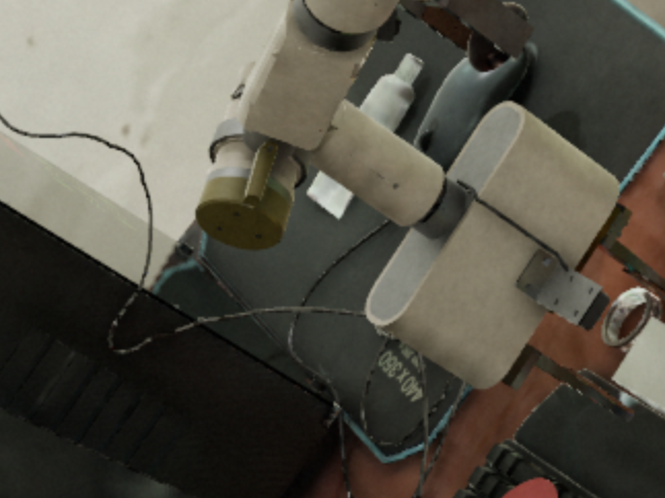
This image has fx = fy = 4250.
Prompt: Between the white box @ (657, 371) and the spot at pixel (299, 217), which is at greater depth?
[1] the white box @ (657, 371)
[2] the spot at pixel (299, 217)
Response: 2

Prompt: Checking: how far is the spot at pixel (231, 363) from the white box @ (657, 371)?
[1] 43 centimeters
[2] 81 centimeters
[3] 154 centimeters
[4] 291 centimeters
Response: 1

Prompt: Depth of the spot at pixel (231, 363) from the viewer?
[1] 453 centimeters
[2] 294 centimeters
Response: 2

